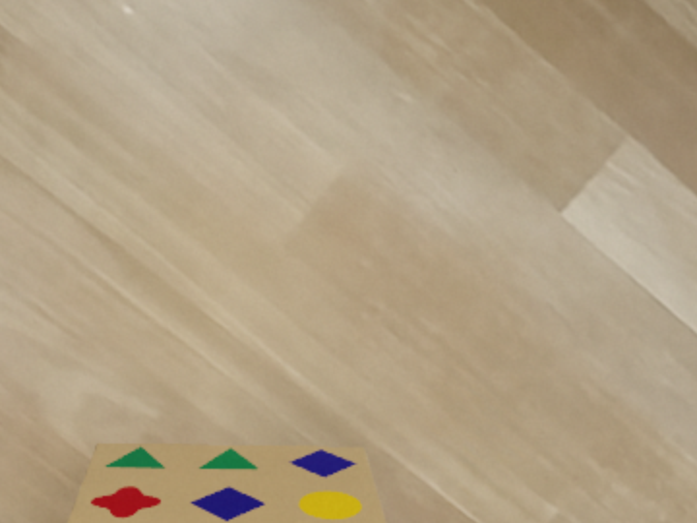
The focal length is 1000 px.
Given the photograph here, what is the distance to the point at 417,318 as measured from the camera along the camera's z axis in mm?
277

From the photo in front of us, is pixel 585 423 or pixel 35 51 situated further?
pixel 585 423

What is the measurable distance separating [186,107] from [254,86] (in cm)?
1.8

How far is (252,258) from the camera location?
269 mm

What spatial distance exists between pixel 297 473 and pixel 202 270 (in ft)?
0.29

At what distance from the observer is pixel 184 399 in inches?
10.86

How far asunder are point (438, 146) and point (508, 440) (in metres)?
0.09

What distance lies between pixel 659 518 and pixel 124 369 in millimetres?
160

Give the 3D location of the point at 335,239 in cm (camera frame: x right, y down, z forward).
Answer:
(-0.4, -0.6, 27.0)

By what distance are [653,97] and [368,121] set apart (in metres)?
0.07

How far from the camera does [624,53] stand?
26.7 centimetres

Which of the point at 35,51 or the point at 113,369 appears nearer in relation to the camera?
the point at 35,51

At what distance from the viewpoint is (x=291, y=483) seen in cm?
19.0

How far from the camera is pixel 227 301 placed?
27.1 cm

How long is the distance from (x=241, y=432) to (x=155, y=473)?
89mm

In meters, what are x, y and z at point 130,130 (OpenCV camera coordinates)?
(-0.057, -0.034, 0.258)

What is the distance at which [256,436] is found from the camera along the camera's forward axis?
28.0cm

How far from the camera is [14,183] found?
258 mm

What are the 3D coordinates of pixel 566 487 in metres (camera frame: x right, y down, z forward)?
(0.062, 0.065, 0.293)

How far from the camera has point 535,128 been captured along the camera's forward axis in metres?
0.27
